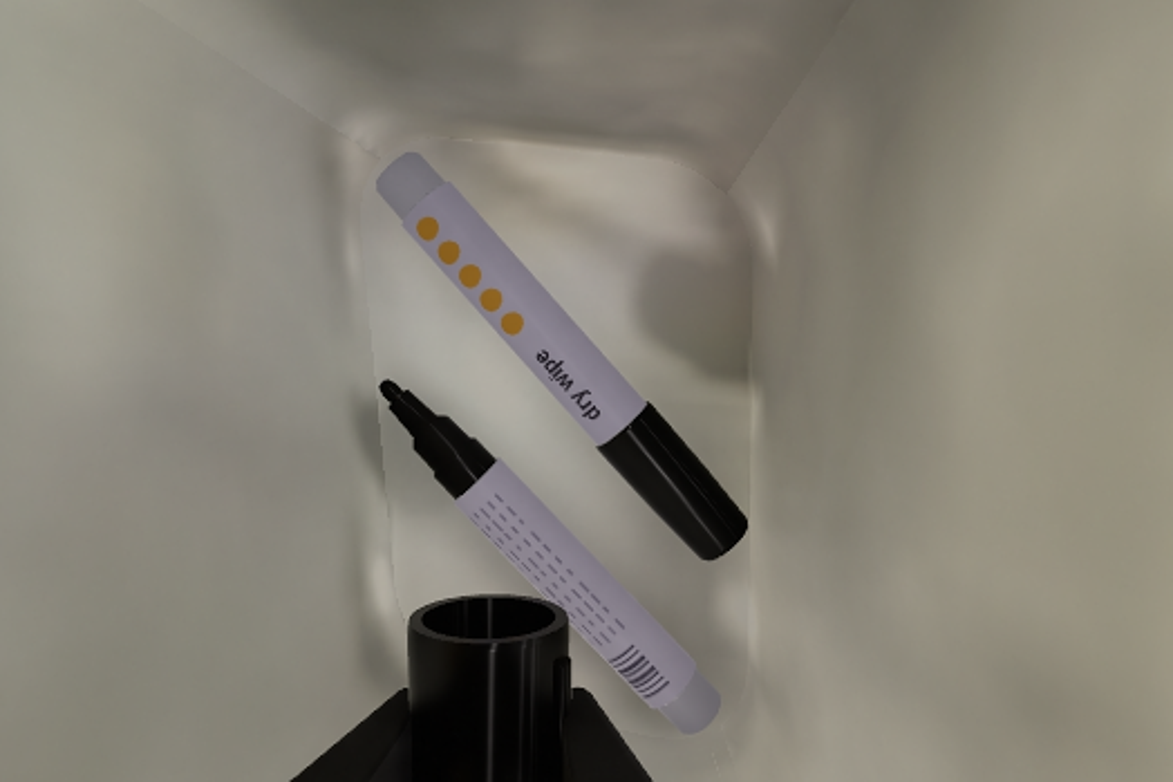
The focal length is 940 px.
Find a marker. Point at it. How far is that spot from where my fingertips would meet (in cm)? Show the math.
Where the fingertips would meet: at (495, 730), depth ≈ 11.7 cm
Marker: at (462, 471), depth ≈ 23.5 cm
Forward = object depth - fingertip depth = 23.5 - 11.7 = 11.8 cm
Right of the fingertips ≈ -1.6 cm
Down from the fingertips ≈ -2.1 cm
Distance = √(forward² + right² + down²) = √(11.8² + (-1.6)² + (-2.1)²) = 12.1 cm
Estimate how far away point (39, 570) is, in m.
0.137
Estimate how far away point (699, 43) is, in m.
0.174
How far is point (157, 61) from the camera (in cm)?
16.1
